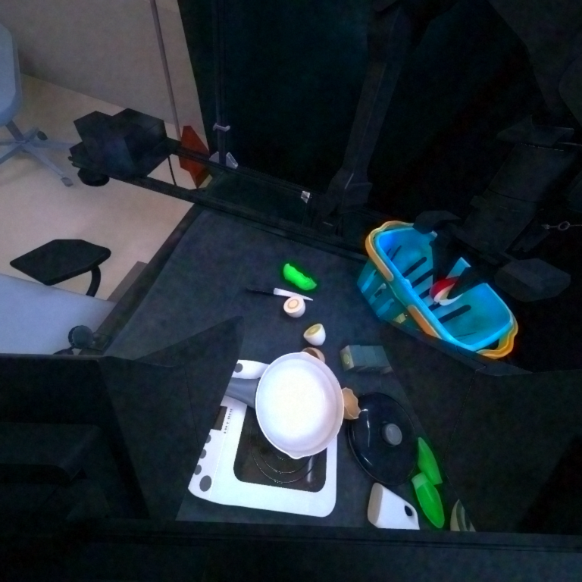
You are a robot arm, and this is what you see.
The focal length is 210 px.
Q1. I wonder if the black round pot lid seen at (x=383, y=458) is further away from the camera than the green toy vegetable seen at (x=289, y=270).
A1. no

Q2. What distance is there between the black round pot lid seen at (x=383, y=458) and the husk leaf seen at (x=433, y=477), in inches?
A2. 3.4 in

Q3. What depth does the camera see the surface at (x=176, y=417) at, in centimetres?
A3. 5.8 cm

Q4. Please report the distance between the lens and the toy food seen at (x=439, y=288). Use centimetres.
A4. 33.0 cm

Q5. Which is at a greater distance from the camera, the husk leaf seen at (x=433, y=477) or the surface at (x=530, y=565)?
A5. the husk leaf seen at (x=433, y=477)

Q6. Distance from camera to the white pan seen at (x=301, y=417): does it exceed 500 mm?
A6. no

